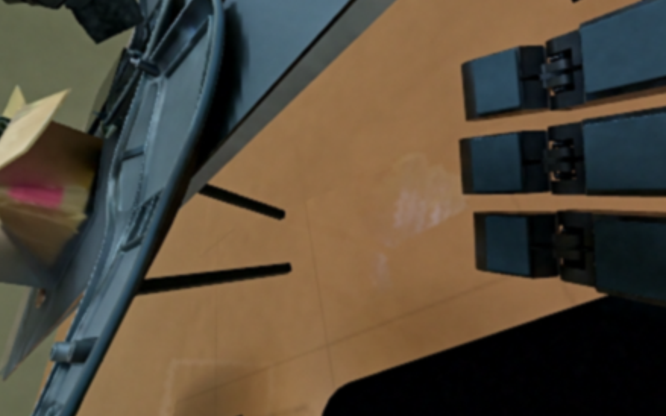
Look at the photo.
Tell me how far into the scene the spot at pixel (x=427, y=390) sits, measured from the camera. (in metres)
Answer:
approx. 0.425 metres
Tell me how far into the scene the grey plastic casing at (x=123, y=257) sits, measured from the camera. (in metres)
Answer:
approx. 0.246 metres
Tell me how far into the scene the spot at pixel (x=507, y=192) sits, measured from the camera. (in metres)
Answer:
approx. 0.152 metres
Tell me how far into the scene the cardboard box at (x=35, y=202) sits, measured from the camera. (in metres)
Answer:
approx. 0.373 metres
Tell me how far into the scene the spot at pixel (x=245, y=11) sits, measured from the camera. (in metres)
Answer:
approx. 0.238 metres
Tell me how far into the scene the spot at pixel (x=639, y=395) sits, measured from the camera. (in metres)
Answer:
approx. 0.313 metres
